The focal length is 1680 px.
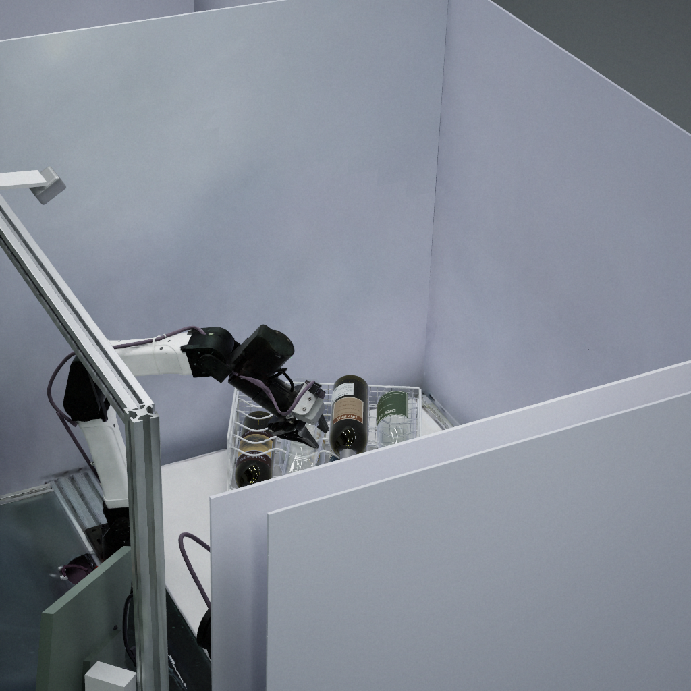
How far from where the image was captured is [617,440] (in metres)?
2.035

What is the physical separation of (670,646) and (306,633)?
2.001 feet

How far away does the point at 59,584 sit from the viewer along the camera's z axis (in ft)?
10.009

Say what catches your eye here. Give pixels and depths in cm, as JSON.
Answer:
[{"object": "dark wine bottle", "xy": [351, 389], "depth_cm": 329.1}, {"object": "white wine rack", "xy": [233, 434], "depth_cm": 324.9}]

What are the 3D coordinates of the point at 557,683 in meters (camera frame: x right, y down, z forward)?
(0.281, 0.449, 2.223)

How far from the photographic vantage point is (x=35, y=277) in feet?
6.646

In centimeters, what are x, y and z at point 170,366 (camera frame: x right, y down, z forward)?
(-29.5, 3.5, 282.3)

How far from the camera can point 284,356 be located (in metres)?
2.780

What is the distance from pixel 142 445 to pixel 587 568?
0.648 m

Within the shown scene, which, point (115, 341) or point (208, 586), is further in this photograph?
point (208, 586)

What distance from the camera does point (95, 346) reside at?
6.283 ft

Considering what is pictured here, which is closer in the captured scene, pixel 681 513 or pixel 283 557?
pixel 283 557

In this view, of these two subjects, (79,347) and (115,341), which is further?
(115,341)

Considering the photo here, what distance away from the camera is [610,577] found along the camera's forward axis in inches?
85.13

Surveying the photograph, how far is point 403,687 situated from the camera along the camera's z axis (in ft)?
6.823

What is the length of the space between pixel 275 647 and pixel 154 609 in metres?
0.146

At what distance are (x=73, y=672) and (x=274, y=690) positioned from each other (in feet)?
0.821

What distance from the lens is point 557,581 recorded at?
6.944ft
